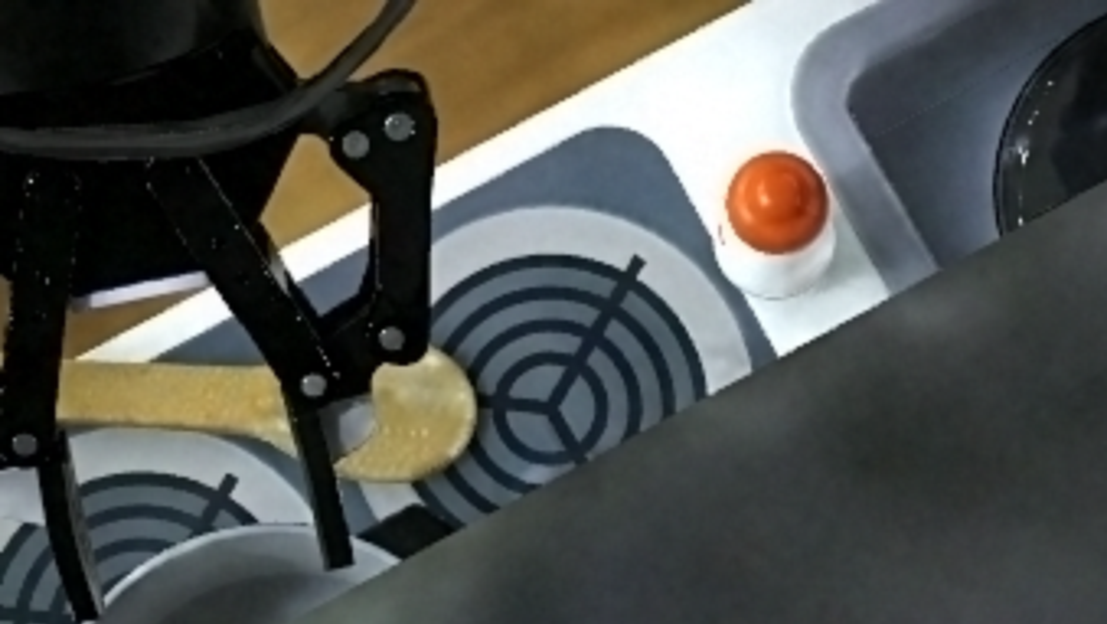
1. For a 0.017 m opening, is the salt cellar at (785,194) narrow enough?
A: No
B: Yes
A
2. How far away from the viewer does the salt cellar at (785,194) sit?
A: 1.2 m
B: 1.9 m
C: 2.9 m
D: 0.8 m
A
